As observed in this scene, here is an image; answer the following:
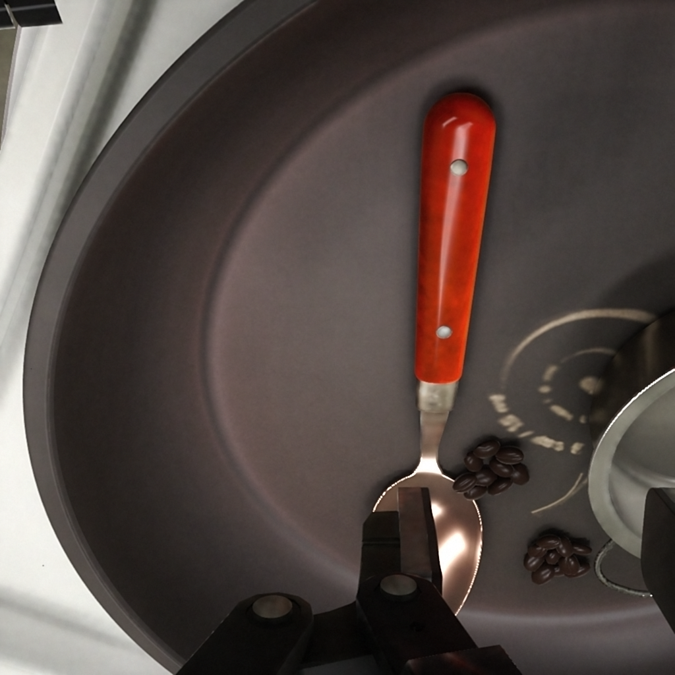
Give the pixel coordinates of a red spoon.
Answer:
(459, 180)

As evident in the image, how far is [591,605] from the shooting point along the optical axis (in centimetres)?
31.1

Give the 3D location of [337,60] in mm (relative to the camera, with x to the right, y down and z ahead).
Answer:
(0, -66, 185)

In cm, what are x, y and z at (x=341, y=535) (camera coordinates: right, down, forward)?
(0.2, 7.5, 29.5)

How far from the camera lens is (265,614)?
0.360 ft

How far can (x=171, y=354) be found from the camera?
0.240m

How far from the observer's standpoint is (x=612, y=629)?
0.313 m

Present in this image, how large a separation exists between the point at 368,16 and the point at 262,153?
0.152 feet

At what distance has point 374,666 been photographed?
0.362 feet

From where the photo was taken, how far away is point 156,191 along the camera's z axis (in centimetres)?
18.8

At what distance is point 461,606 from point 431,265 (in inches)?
5.41

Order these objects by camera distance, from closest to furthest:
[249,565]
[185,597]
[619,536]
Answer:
[619,536], [185,597], [249,565]

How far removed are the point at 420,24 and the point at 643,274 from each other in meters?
0.097

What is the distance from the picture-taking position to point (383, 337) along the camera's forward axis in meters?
0.241

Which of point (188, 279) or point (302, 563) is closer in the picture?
point (188, 279)

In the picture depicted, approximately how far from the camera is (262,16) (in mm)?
136

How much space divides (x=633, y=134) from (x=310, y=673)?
0.156 m

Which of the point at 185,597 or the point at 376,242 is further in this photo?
the point at 185,597
